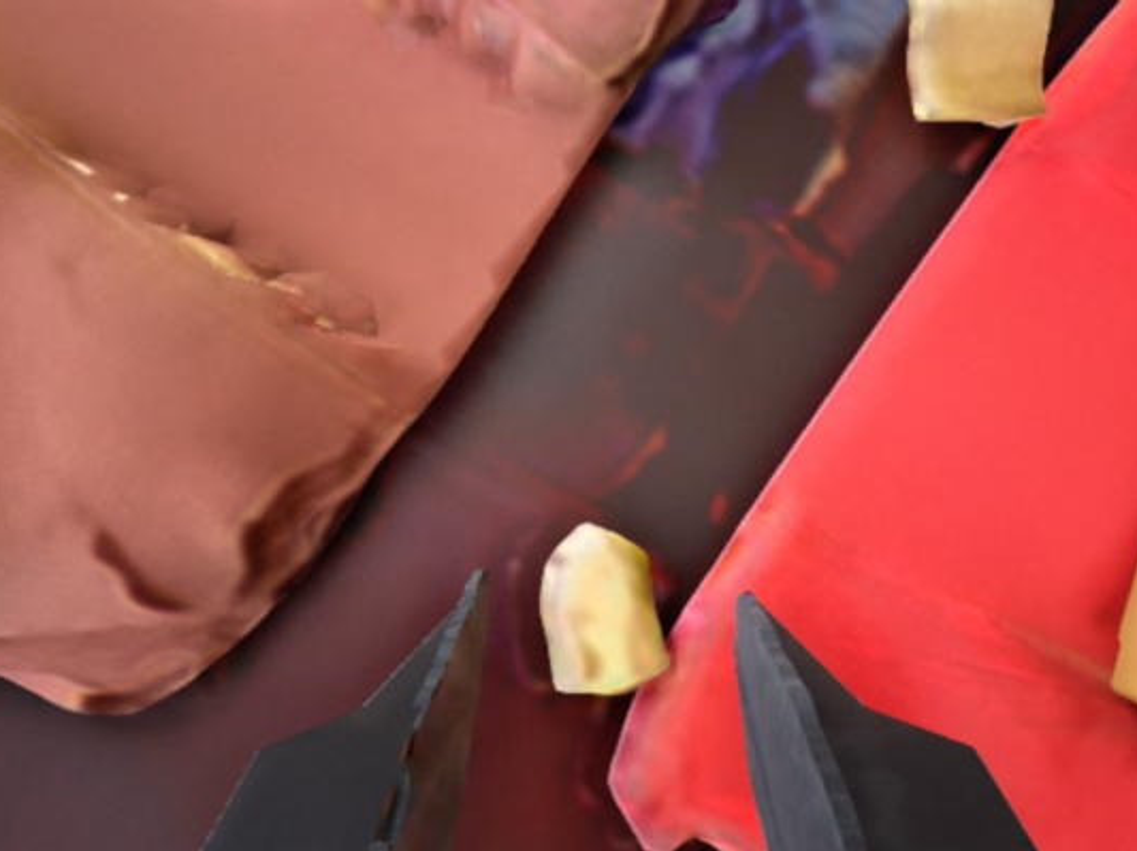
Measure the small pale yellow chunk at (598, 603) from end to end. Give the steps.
Real span: about 2.2 cm
Edges: (584, 523), (615, 694)
Span in pixels = sqrt((615 - 584)^2 + (694 - 523)^2) = 174 px
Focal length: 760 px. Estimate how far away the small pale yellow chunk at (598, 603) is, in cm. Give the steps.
Depth = focal length * real span / span in pixels = 760 * 2.2 / 174 = 9.6 cm
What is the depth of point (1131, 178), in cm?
10.5
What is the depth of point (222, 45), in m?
0.108
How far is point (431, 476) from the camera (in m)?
0.105
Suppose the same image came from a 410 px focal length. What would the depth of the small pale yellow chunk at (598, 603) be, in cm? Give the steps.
Depth = focal length * real span / span in pixels = 410 * 2.2 / 174 = 5.2 cm
